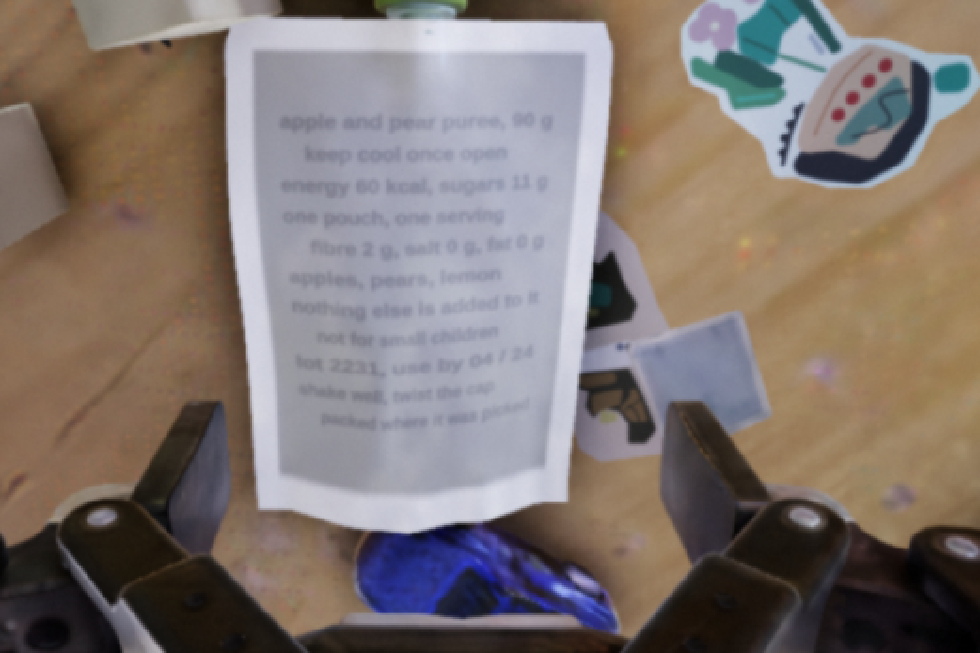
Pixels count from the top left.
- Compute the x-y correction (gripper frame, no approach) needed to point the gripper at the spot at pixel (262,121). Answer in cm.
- It's 3.7 centimetres left and 5.9 centimetres up.
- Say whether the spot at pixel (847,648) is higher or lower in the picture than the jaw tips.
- In the picture, the spot at pixel (847,648) appears lower than the jaw tips.
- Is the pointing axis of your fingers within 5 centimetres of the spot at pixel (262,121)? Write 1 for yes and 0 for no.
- 0
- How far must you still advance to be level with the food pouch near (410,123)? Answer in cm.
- I'd say 1.5 centimetres.
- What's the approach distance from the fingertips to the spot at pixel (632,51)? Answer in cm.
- Still 3.3 centimetres.
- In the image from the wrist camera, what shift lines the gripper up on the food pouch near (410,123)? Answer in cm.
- Translate 0.7 centimetres left and 5.9 centimetres up.
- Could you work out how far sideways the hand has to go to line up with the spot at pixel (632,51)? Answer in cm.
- Approximately 4.2 centimetres right.
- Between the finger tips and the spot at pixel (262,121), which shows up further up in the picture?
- In the picture, the spot at pixel (262,121) appears further up.
